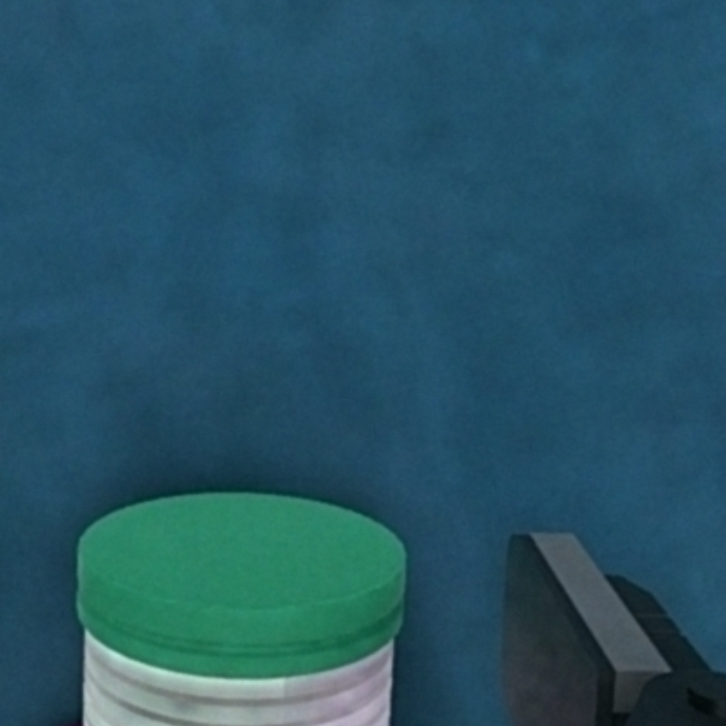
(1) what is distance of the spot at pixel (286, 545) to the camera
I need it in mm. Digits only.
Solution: 160
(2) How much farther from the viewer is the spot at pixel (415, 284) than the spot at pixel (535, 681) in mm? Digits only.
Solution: 48
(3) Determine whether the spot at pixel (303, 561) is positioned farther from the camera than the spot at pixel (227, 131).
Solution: nope
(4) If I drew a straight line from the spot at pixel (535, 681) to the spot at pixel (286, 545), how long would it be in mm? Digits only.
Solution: 37
